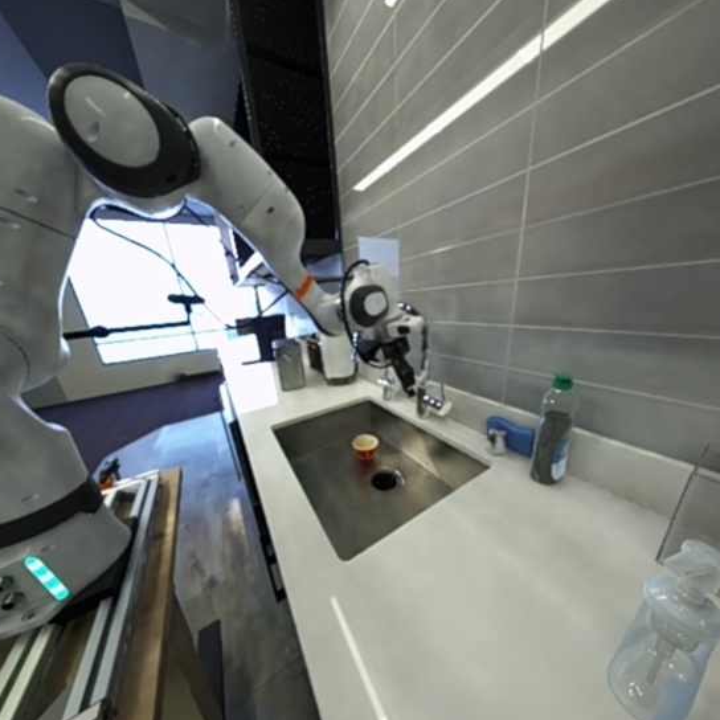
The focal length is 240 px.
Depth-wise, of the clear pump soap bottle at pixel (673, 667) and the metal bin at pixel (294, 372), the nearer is the clear pump soap bottle.
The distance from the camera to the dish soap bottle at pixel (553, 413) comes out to 456mm.
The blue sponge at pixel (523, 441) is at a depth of 566mm.
